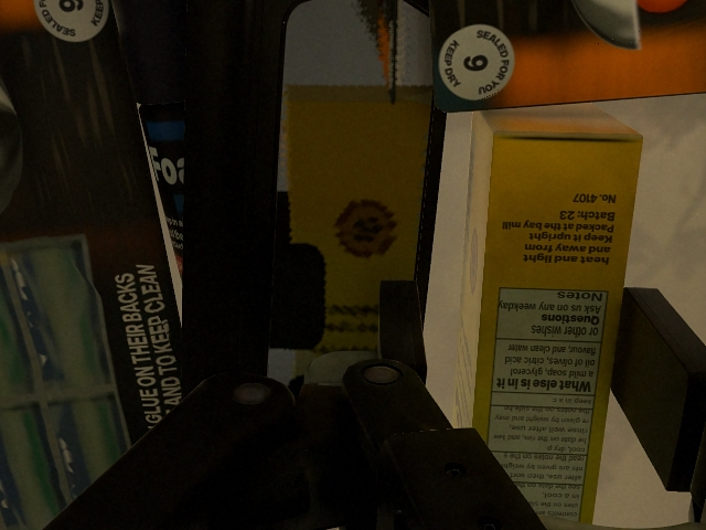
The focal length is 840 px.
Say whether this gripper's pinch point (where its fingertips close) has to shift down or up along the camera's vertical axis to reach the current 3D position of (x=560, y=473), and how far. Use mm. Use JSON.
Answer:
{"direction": "down", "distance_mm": 29}

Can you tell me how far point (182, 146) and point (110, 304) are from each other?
0.05 metres

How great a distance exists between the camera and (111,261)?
18.4 cm

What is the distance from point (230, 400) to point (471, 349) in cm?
7.1

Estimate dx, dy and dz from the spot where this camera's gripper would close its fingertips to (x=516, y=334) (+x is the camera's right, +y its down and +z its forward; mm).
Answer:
(-1, 0, -10)

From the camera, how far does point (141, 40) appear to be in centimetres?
15.5

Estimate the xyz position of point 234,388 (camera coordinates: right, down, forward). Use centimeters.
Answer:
(-1.6, 1.7, 11.6)

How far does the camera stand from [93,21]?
0.17 m

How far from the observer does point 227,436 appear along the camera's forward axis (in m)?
0.10

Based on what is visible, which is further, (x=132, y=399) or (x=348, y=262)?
(x=132, y=399)

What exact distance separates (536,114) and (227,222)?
0.213 ft

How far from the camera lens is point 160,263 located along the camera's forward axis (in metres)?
0.18

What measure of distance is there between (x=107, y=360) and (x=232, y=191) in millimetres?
67

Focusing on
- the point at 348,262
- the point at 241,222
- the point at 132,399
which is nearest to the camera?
the point at 241,222

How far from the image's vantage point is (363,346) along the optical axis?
0.18 metres

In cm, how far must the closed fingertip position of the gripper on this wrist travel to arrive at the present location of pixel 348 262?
3.5

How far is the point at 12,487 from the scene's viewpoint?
7.93 inches

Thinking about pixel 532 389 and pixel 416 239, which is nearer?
pixel 532 389

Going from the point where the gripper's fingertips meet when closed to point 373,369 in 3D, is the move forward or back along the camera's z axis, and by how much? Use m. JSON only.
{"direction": "back", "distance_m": 0.047}

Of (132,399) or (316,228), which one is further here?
(132,399)

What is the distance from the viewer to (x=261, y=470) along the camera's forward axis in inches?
4.41

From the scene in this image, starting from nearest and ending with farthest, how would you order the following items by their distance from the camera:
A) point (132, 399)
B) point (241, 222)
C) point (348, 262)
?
point (241, 222) < point (348, 262) < point (132, 399)

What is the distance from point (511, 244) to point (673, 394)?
0.04 m

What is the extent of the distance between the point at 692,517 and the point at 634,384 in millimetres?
31

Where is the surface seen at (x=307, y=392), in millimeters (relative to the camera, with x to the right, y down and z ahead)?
(-7, 19, 126)

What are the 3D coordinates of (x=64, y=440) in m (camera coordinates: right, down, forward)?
(-0.068, 0.041, 0.198)

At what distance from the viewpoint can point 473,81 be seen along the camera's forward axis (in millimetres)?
164
